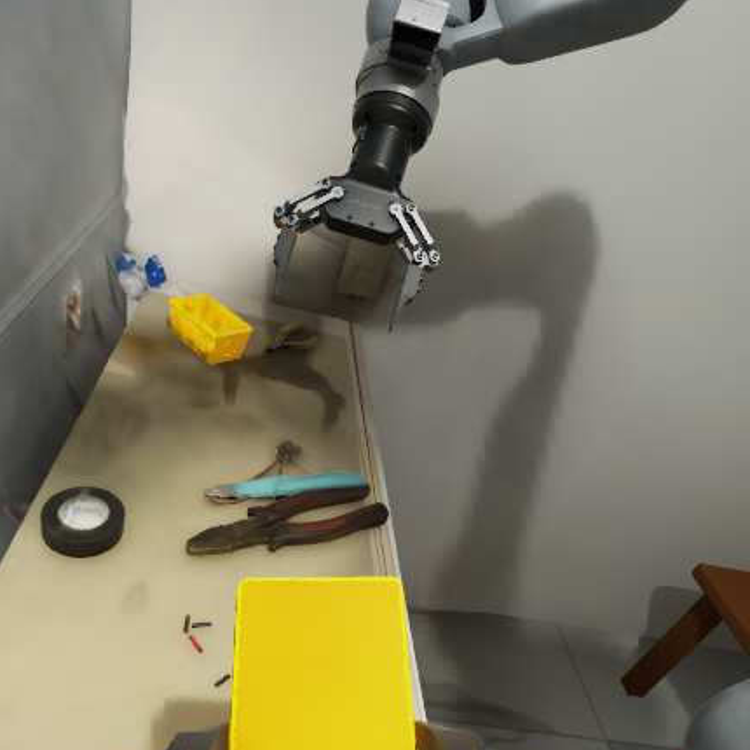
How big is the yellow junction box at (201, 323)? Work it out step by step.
Physical size ~ 12.1 cm
Opposite edges: (169, 299), (242, 353)
Size in the image = sqrt((242 - 169)**2 + (353 - 299)**2) = 91 px
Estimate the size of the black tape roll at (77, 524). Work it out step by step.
Physical size ~ 6.5 cm
Opposite edges: (40, 522), (123, 522)
Size in the image = 123 - 40 = 83 px
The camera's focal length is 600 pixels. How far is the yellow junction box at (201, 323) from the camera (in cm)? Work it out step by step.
Depth = focal length * physical size / size in the image = 600 * 12.1 / 91 = 79.8 cm
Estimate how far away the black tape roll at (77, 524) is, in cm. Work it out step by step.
Depth = focal length * physical size / size in the image = 600 * 6.5 / 83 = 47.0 cm
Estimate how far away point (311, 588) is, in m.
0.204
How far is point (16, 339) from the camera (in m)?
0.562
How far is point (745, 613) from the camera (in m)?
1.289
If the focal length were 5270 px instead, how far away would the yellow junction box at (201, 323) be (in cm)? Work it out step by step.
Depth = focal length * physical size / size in the image = 5270 * 12.1 / 91 = 700.7 cm
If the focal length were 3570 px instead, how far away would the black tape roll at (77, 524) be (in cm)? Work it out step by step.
Depth = focal length * physical size / size in the image = 3570 * 6.5 / 83 = 279.6 cm
